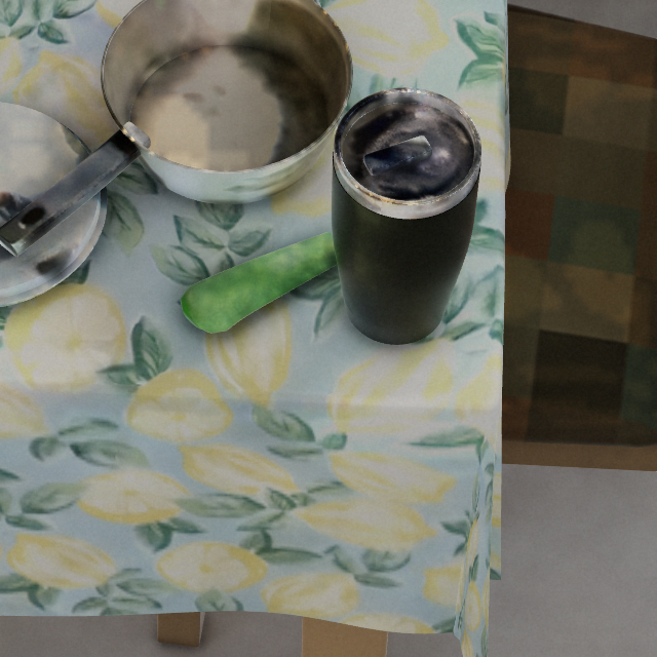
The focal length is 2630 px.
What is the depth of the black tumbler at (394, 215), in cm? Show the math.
True size: about 8.5 cm
Edge pixels: (331, 213), (474, 219)
Size in pixels = sqrt((474 - 331)^2 + (219 - 213)^2) = 143 px
Distance = focal length * true size / size in pixels = 2630 * 8.5 / 143 = 156.3 cm
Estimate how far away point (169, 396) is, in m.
1.65
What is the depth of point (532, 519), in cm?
246.3
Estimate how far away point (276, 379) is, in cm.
165.3
